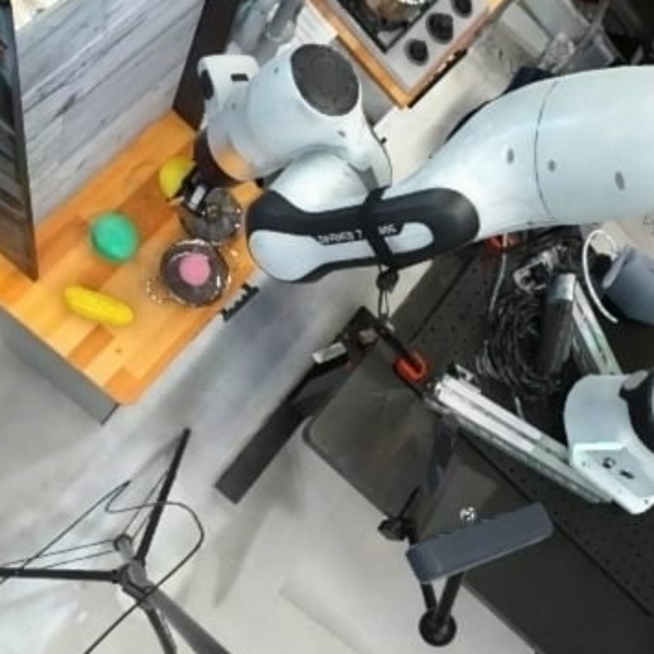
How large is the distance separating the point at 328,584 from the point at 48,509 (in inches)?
26.09

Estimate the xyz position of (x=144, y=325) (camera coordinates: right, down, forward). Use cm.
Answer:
(-25.7, 0.0, 94.1)

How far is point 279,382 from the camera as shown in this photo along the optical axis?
5.300ft

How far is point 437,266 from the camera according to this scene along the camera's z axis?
100.7 cm

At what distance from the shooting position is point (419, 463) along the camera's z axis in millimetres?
909

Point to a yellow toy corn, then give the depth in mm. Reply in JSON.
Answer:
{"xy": [89, 304], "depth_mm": 886}

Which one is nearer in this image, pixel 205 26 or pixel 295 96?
pixel 295 96

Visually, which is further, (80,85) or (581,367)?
(581,367)

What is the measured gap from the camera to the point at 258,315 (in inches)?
64.54

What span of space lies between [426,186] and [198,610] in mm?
1183

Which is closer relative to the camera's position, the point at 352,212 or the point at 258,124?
the point at 352,212

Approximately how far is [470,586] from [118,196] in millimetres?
749

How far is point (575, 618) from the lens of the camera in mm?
952

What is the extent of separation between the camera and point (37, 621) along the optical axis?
1272 millimetres

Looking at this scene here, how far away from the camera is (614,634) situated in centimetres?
97.4

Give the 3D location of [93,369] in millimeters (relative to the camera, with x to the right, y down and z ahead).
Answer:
(-317, 60, 897)

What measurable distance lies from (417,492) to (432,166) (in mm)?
479

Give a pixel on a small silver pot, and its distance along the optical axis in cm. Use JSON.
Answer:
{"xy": [214, 256], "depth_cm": 98.9}

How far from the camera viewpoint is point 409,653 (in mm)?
1566
